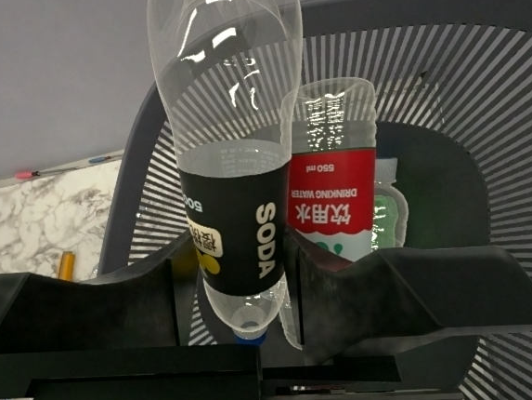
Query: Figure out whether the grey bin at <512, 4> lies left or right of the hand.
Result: Right
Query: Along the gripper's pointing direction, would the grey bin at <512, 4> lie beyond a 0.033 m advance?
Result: Yes
